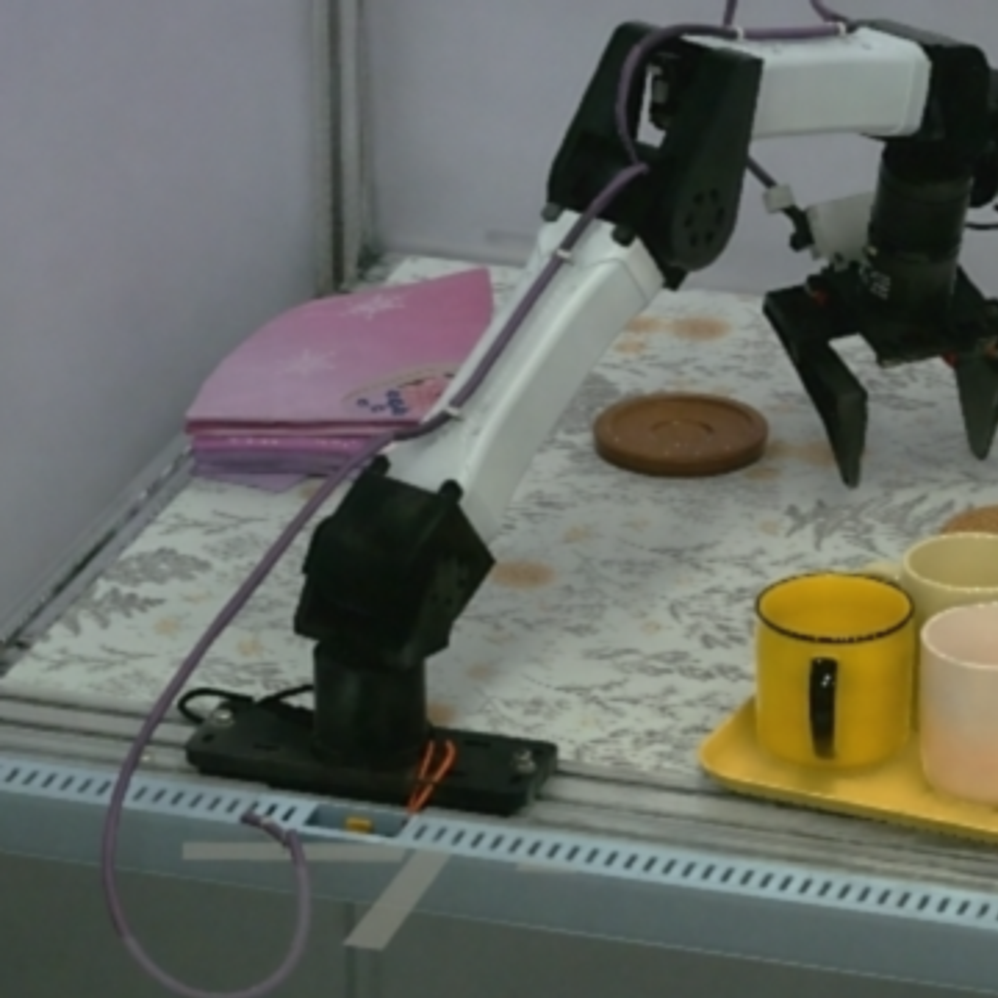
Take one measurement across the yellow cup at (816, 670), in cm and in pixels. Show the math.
Actual size ~ 8.8 cm
Opposite edges: (754, 670), (912, 670)
Size in the image = 912 - 754 = 158 px
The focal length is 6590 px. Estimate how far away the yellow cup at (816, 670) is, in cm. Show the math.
Depth = focal length * actual size / size in the image = 6590 * 8.8 / 158 = 367.0 cm
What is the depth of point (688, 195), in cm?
369.0
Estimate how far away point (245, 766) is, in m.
3.657
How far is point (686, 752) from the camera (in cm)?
370.7
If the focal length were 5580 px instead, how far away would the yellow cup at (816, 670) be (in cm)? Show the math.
Depth = focal length * actual size / size in the image = 5580 * 8.8 / 158 = 310.8 cm
